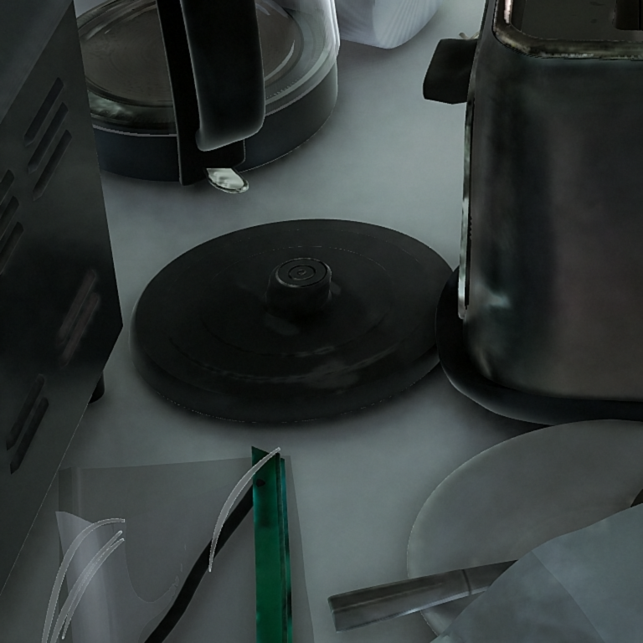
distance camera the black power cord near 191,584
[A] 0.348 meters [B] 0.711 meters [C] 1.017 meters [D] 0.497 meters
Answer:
[C] 1.017 meters
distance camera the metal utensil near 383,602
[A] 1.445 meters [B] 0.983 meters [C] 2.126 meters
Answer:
[B] 0.983 meters
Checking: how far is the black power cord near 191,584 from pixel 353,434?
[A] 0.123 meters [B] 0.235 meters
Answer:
[A] 0.123 meters
